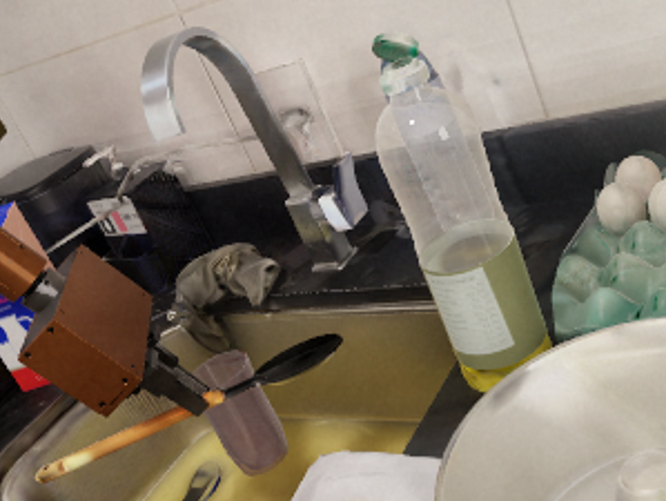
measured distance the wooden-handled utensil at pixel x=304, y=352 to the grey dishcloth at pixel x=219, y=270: 24.4 centimeters
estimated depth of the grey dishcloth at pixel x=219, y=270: 101.7 centimeters
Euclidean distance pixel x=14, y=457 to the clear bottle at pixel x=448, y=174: 59.1 centimeters
